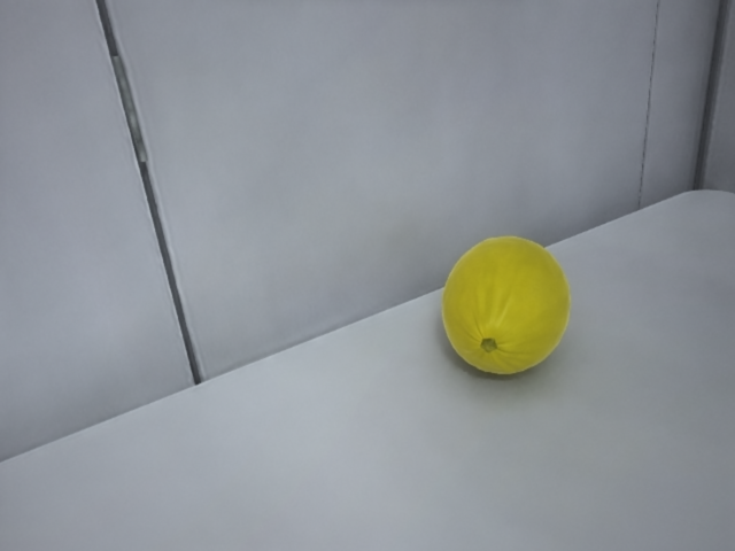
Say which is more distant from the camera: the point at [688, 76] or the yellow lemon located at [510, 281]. point at [688, 76]
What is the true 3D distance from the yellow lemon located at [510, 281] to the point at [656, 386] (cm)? 9.2
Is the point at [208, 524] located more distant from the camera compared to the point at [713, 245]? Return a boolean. false
